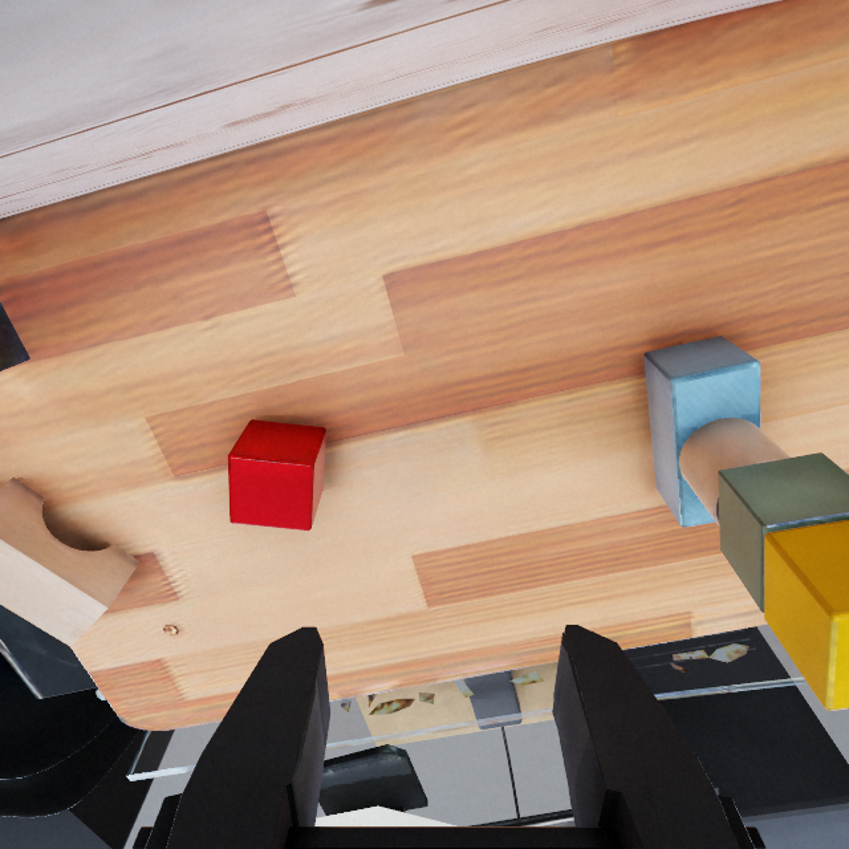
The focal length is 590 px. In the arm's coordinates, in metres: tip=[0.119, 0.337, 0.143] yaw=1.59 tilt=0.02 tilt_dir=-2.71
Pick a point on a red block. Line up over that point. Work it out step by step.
Red block: pixel (267, 459)
Going straight down, the gripper lands at: (436, 435)
Gap right in the picture ≈ -0.059 m
Gap up in the picture ≈ 0.005 m (as if seen from straight overhead; perspective puts the point's pixel below the landing spot)
Picture right, in the arm's axes = (cos(yaw), sin(yaw)) = (cos(1.59), sin(1.59)) = (-0.019, 1.000)
Picture up, in the arm's axes = (-sin(yaw), cos(yaw)) = (-1.000, -0.019)
Move = gap right * picture right + gap up * picture up = -0.059 * (-0.019, 1.000) + 0.005 * (-1.000, -0.019) = (-0.004, -0.059) m
Target = tip + move = (0.119, 0.337) + (-0.004, -0.059) = (0.115, 0.278) m
Length of the move = sqrt((-0.004)^2 + (-0.059)^2) = 0.059 m
Lined up to begin with (within 0.02 m)? 0.059 >= 0.02, so no
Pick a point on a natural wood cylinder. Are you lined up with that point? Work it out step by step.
Natural wood cylinder: pixel (703, 455)
Going straight down, the gripper lands at: (436, 435)
Gap right in the picture ≈ 0.084 m
Gap up in the picture ≈ 0.014 m (as if seen from straight overhead; perspective puts the point's pixel below the landing spot)
Picture right, in the arm's axes = (cos(yaw), sin(yaw)) = (cos(1.59), sin(1.59)) = (-0.019, 1.000)
Picture up, in the arm's axes = (-sin(yaw), cos(yaw)) = (-1.000, -0.019)
Move = gap right * picture right + gap up * picture up = 0.084 * (-0.019, 1.000) + 0.014 * (-1.000, -0.019) = (-0.016, 0.084) m
Target = tip + move = (0.119, 0.337) + (-0.016, 0.084) = (0.103, 0.421) m
Length of the move = sqrt((-0.016)^2 + 0.084^2) = 0.086 m
Lined up (within 0.02 m)? 0.086 >= 0.02, so no
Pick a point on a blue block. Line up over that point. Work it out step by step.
Blue block: pixel (677, 390)
Going straight down, the gripper lands at: (436, 435)
Gap right in the picture ≈ 0.078 m
Gap up in the picture ≈ 0.032 m
Picture right, in the arm's axes = (cos(yaw), sin(yaw)) = (cos(1.59), sin(1.59)) = (-0.019, 1.000)
Picture up, in the arm's axes = (-sin(yaw), cos(yaw)) = (-1.000, -0.019)
Move = gap right * picture right + gap up * picture up = 0.078 * (-0.019, 1.000) + 0.032 * (-1.000, -0.019) = (-0.033, 0.077) m
Target = tip + move = (0.119, 0.337) + (-0.033, 0.077) = (0.086, 0.414) m
Length of the move = sqrt((-0.033)^2 + 0.077^2) = 0.084 m
Lined up to begin with (within 0.02 m)? 0.084 >= 0.02, so no
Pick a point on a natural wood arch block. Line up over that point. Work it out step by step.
Natural wood arch block: pixel (40, 583)
Going straight down, the gripper lands at: (436, 435)
Gap right in the picture ≈ -0.154 m
Gap up in the picture ≈ -0.051 m
Picture right, in the arm's axes = (cos(yaw), sin(yaw)) = (cos(1.59), sin(1.59)) = (-0.019, 1.000)
Picture up, in the arm's axes = (-sin(yaw), cos(yaw)) = (-1.000, -0.019)
Move = gap right * picture right + gap up * picture up = -0.154 * (-0.019, 1.000) + (-0.051) * (-1.000, -0.019) = (0.054, -0.153) m
Target = tip + move = (0.119, 0.337) + (0.054, -0.153) = (0.173, 0.184) m
Length of the move = sqrt(0.054^2 + (-0.153)^2) = 0.162 m
Lined up to begin with (within 0.02 m)? 0.162 >= 0.02, so no
